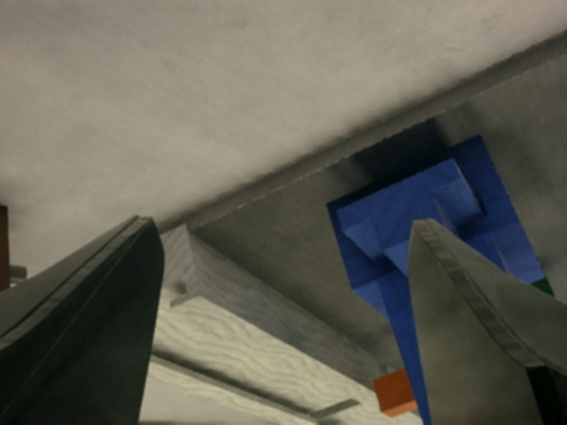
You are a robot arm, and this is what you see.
| the point at x=522, y=59 range from camera (inches) | 9.1 |
| the point at x=522, y=59 to the point at x=443, y=359 dist (inches) | 5.8 |
| depth at the point at x=225, y=59 (inches) | 8.2 |
| which farther the point at x=128, y=347 vs the point at x=369, y=399 | point at x=369, y=399 |
| viewer distance to the point at x=116, y=209 (inches) | 10.2 |
| 3D dist the point at x=116, y=209 to the point at x=225, y=59 (inches) | 3.1 |
